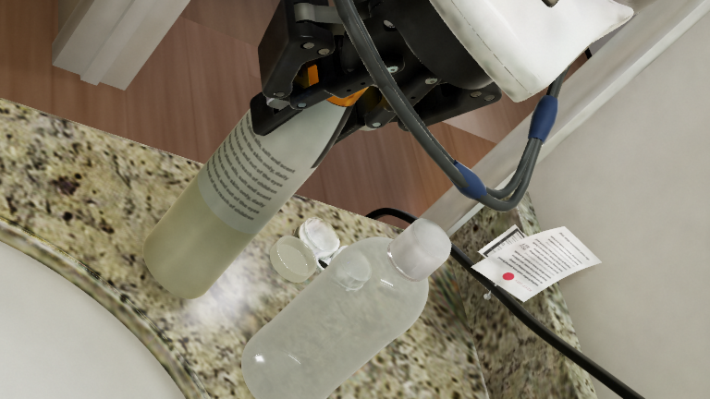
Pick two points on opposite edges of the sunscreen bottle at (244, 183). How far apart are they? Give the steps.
True size ~ 4.9 cm
Edges: (210, 157), (278, 210)
Apparent size = sqrt((278 - 210)**2 + (210 - 157)**2) = 86 px
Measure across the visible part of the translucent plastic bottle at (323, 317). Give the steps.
True size ~ 5.7 cm
Edges: (300, 291), (364, 364)
Apparent size = sqrt((364 - 300)**2 + (364 - 291)**2) = 97 px
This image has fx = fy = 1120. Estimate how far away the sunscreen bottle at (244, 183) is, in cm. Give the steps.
Distance from the camera = focal length * true size / apparent size = 1120 * 4.9 / 86 = 63.8 cm
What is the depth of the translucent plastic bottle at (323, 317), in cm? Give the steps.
Distance from the camera = focal length * true size / apparent size = 1120 * 5.7 / 97 = 65.8 cm
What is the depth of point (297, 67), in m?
0.526
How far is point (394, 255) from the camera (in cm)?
61.9
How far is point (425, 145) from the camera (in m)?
0.452
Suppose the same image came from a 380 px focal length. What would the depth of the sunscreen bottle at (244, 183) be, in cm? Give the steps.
Distance from the camera = focal length * true size / apparent size = 380 * 4.9 / 86 = 21.7 cm
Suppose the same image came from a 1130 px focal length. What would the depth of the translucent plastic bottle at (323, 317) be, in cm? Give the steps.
Distance from the camera = focal length * true size / apparent size = 1130 * 5.7 / 97 = 66.4 cm
